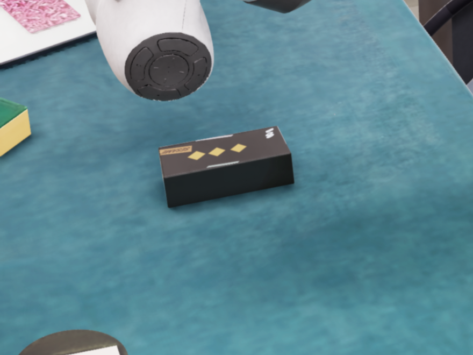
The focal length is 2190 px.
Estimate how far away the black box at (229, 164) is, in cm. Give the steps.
Real size ~ 11.3 cm
Edges: (162, 177), (291, 154)
Size in pixels = sqrt((291 - 162)**2 + (177 - 154)**2) = 131 px
Depth = focal length * real size / size in pixels = 2190 * 11.3 / 131 = 188.9 cm
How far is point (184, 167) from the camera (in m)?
1.887
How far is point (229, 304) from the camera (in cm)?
177.3
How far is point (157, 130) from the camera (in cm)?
200.6
